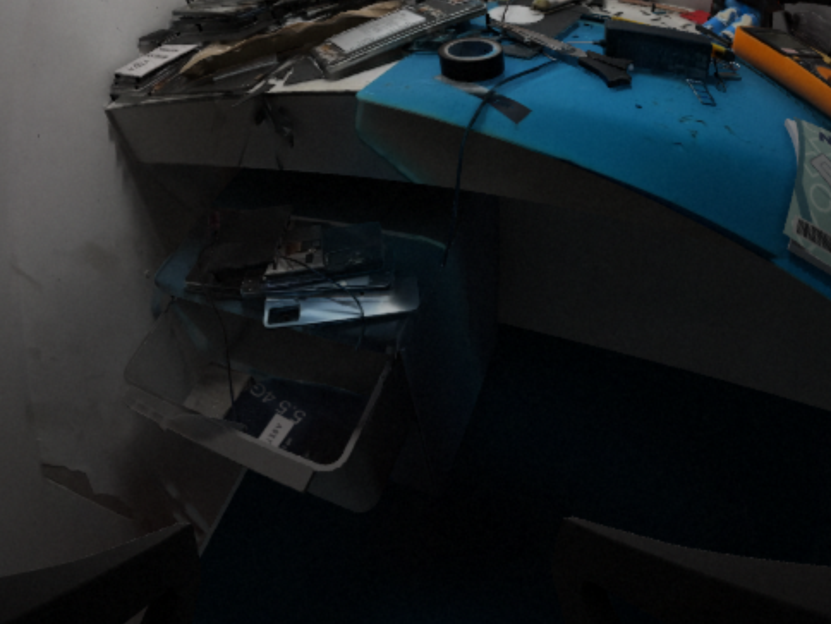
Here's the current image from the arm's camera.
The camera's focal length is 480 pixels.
<question>Need the vertical delta between the gripper's pointing axis and the scissors in tool coordinates. (in cm) Reply in plain English.</question>
<answer>According to the wrist camera, the scissors sit relative to the claw's center line at 20.0 centimetres up.</answer>
<question>wrist view, how much up or down to line the jaws with the blue work mat located at [663, 140] in cm? Reply in plain English.</question>
<answer>In the end effector frame, the vertical misalignment between the approach axis and the blue work mat located at [663, 140] is 13.6 centimetres up.</answer>
<question>To grab the scissors, do I steer left or right? Reply in plain English.</question>
<answer>To bring the tool in line with the scissors, nudge it right.</answer>
<question>Give the straight-line distance between point [804, 167] and the tool tip. (in cm) Reply in plain English.</question>
<answer>Point [804, 167] is located 35.0 centimetres from the end effector's fingertips.</answer>
<question>Is the gripper going to be short of the blue work mat located at [663, 140] even after moving 8.6 centimetres in the direction it points?</question>
<answer>yes</answer>
<question>Determine if the blue work mat located at [663, 140] is positioned left of the end effector.</question>
<answer>no</answer>
